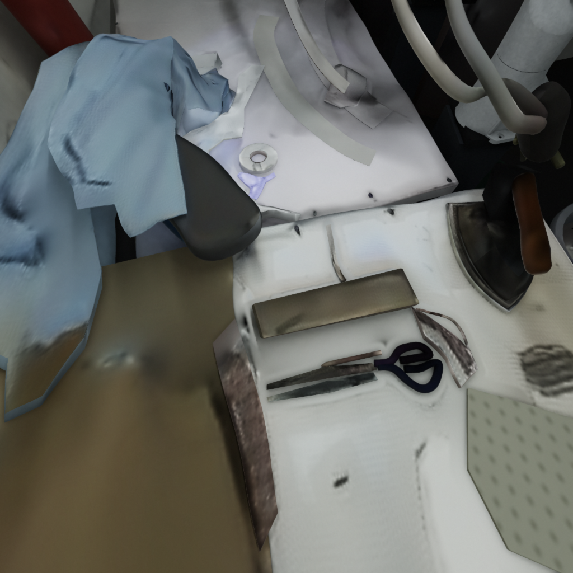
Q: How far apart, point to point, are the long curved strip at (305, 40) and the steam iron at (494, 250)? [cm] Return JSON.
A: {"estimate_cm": 58.8}
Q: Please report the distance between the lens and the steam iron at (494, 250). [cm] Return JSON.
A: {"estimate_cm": 51.1}
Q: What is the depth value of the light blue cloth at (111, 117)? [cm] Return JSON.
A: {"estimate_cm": 51.7}
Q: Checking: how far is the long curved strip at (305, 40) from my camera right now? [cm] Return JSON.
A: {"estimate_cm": 64.4}
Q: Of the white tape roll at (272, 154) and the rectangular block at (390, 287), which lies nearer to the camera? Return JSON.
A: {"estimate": "rectangular block"}
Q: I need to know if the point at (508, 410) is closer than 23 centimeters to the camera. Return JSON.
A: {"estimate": false}
